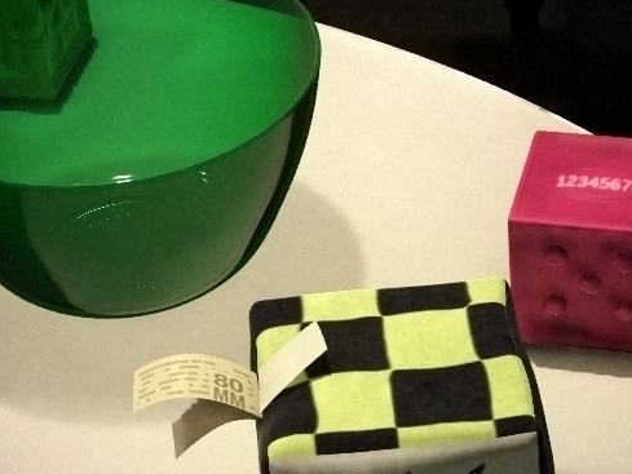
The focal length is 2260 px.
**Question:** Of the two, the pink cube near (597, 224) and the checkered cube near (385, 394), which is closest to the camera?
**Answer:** The checkered cube.

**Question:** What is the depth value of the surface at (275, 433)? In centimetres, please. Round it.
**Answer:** It's about 62 centimetres away.

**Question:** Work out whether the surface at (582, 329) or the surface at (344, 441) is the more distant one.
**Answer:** The surface at (582, 329) lies farther out.

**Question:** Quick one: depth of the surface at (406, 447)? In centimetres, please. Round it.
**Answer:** Its depth is about 62 centimetres.

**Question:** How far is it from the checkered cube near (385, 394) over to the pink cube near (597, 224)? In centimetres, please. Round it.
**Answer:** The distance is about 14 centimetres.

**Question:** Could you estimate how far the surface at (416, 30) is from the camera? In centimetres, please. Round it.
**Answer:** Approximately 236 centimetres.

